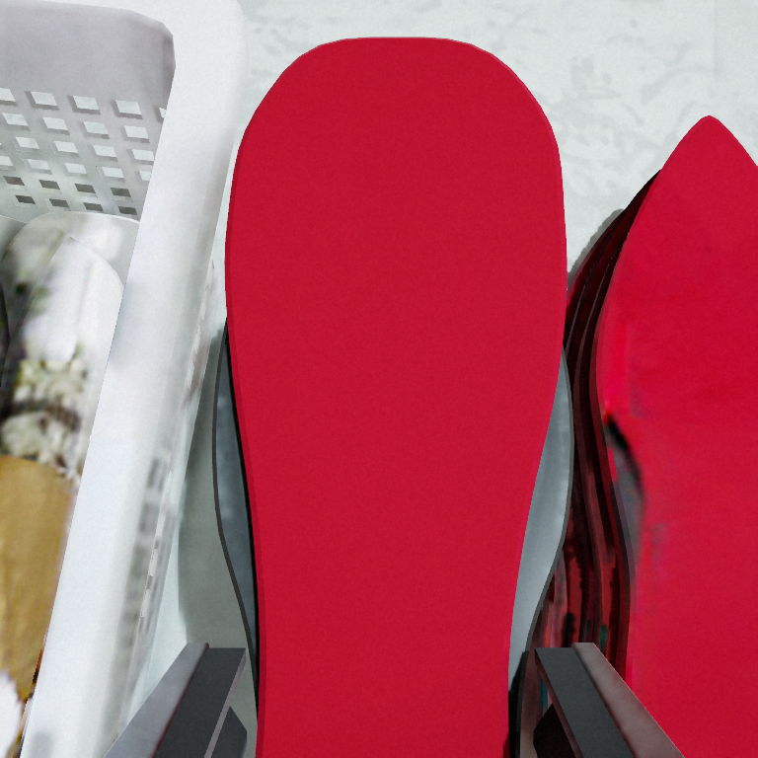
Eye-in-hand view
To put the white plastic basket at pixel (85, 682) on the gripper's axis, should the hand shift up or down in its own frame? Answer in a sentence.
It's down in the gripper's frame.

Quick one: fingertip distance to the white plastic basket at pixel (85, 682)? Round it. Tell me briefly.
Around 8 cm, I'd say.

